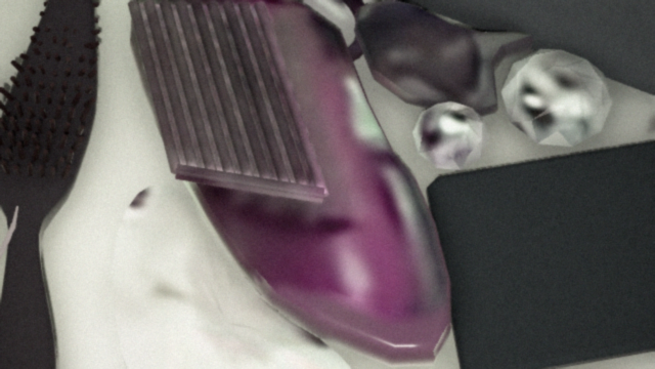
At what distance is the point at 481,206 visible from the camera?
871 mm

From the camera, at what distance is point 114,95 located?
889 millimetres

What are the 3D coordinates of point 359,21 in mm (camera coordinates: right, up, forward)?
(12, 61, 895)

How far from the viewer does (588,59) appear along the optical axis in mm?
893

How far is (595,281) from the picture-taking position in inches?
33.91

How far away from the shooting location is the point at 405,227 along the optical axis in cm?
85.4

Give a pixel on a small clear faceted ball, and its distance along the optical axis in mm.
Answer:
(439, 140), 875 mm

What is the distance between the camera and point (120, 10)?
904 millimetres

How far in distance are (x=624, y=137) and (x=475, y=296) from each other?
0.090m

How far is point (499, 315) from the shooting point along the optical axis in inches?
33.62

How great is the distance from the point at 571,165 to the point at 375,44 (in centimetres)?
8.6

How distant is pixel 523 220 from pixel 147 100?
0.144 meters

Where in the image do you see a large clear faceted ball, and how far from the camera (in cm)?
(555,110), 88.2 cm

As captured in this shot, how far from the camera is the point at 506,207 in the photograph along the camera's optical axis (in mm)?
871

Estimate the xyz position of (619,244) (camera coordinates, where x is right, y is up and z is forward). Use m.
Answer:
(0.106, -0.022, 0.868)

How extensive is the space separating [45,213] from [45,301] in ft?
0.111
